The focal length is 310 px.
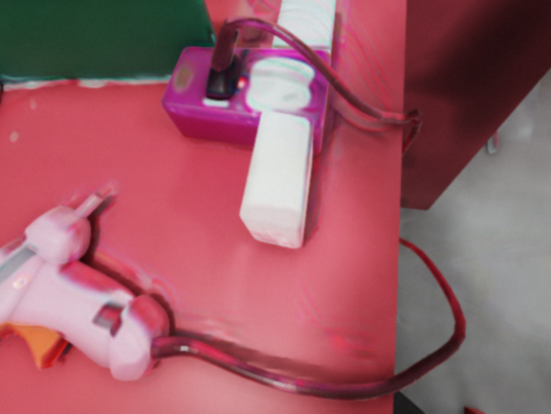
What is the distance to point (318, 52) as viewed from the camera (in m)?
0.184

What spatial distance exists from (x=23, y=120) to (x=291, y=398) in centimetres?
26.5

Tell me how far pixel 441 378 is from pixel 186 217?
847 mm

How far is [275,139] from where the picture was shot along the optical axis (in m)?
0.155

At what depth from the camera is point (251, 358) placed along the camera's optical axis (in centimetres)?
16.5

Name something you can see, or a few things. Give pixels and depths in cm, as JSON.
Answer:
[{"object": "white charger", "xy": [262, 200], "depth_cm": 14.5}, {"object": "red cable", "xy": [358, 392], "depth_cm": 14.0}]

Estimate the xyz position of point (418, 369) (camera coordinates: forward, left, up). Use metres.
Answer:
(0.153, -0.072, -0.081)

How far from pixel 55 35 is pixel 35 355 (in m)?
0.186

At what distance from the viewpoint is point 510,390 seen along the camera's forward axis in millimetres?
740

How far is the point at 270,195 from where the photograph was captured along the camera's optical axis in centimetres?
14.5

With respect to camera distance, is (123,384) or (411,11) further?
(411,11)

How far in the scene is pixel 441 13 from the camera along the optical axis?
0.353 meters

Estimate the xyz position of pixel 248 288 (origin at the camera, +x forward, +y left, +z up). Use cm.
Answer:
(17.7, 1.6, -4.7)

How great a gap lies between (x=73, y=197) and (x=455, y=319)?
0.847ft

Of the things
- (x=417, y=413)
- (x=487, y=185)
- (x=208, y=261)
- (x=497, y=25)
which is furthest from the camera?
(x=487, y=185)

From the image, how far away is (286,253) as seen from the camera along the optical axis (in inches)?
7.16

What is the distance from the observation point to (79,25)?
187 mm

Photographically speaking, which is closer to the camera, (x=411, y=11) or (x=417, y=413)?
(x=411, y=11)
